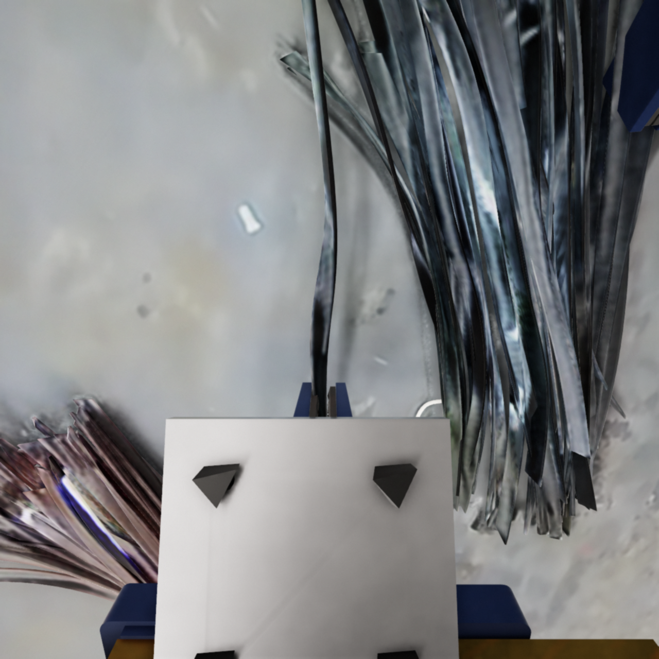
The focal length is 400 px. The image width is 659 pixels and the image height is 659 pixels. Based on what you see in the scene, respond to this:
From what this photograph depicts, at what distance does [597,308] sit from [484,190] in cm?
7.0

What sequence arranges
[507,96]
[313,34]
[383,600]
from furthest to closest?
[507,96]
[313,34]
[383,600]

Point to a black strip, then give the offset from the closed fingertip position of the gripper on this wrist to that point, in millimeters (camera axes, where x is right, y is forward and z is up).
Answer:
(323,279), offset (0, -18, 49)

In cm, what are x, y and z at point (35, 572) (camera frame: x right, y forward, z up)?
(-14.2, 19.3, -11.8)

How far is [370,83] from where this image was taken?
0.14 metres

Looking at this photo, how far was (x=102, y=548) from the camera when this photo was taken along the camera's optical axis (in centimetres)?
17.3

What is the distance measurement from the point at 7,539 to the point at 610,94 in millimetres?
304

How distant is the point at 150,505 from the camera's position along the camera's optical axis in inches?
6.99

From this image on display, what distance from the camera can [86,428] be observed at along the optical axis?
0.574ft

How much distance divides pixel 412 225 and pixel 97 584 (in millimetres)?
214

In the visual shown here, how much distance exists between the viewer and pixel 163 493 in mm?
37

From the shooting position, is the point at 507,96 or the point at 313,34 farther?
the point at 507,96

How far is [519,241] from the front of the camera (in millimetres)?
144

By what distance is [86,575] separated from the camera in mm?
186

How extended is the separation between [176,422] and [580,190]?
15.2 centimetres

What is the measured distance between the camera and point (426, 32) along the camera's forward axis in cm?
13.0

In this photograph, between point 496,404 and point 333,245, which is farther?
point 496,404

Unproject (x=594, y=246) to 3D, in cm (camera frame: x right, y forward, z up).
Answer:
(10.1, 15.1, 3.1)
